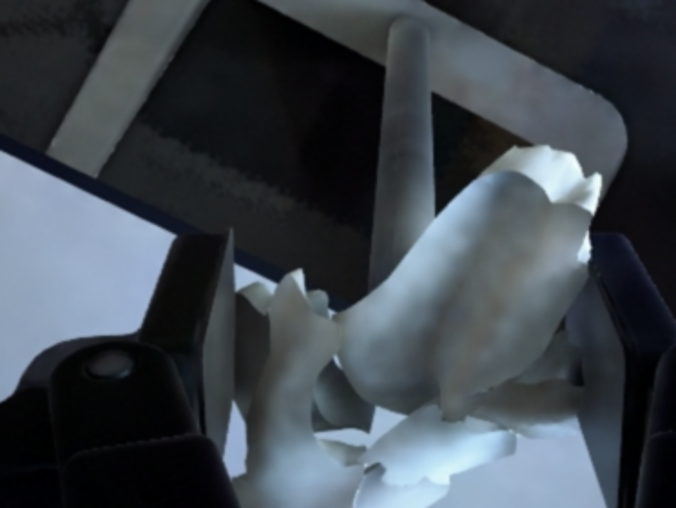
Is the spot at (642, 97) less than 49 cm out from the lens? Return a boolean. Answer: false
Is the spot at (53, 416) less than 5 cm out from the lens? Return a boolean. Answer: false
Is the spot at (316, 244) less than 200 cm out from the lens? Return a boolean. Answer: true
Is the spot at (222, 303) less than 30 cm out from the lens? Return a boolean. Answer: true
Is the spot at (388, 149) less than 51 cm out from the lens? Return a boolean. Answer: false
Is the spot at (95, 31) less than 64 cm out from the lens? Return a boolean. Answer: false
